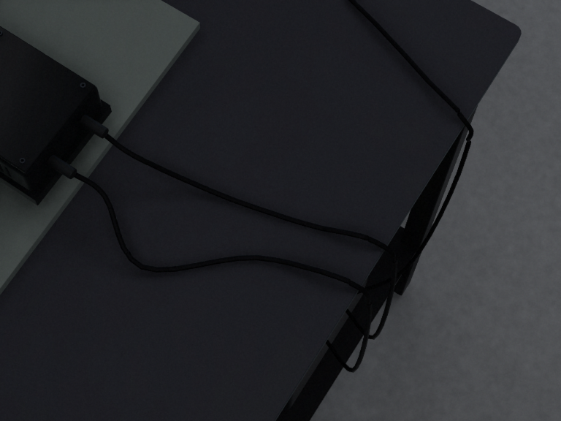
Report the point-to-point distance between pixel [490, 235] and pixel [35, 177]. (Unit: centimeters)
90.9 centimetres
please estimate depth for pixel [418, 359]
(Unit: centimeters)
167.9 centimetres
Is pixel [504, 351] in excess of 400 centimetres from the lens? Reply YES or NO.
NO
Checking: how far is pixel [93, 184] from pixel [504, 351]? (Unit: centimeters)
84.6 centimetres
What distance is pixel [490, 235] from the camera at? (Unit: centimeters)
174.4 centimetres
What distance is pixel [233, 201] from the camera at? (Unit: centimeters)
102.3 centimetres
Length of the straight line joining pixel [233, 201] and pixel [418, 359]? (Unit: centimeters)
71.9 centimetres
